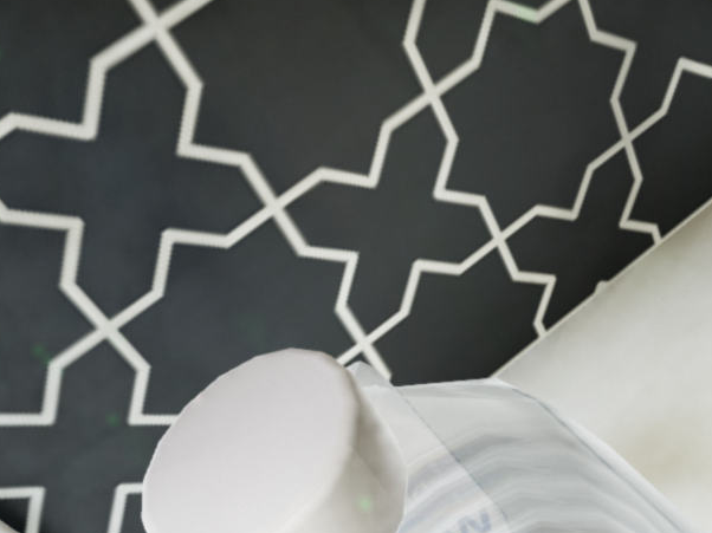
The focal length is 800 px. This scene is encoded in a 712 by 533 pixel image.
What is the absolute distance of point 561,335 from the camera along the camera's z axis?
0.54 metres

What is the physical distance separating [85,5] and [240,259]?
0.14 m

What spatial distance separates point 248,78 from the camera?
1.290ft

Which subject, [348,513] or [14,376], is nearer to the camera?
[348,513]

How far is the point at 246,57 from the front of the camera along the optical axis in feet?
1.28

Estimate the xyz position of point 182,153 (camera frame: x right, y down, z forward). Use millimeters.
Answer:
(-85, -55, 392)

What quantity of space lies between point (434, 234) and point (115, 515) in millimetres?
245

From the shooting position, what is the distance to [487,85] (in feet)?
1.49

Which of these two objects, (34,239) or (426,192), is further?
(426,192)

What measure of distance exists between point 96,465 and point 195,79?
8.41 inches

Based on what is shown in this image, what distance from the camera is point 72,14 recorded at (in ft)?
1.15

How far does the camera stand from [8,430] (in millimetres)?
404

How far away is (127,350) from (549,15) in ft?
0.97

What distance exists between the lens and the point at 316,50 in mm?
403

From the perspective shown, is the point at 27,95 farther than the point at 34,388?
No

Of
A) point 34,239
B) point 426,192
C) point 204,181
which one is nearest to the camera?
point 34,239

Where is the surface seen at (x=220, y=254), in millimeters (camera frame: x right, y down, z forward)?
(-71, -6, 420)

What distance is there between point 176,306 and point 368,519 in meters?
0.31

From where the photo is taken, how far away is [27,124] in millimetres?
357

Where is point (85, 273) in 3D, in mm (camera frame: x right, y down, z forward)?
(-133, 4, 392)

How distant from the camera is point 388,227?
1.507ft

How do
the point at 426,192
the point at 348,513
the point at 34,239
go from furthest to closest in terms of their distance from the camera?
the point at 426,192, the point at 34,239, the point at 348,513

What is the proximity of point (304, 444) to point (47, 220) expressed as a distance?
0.947 ft
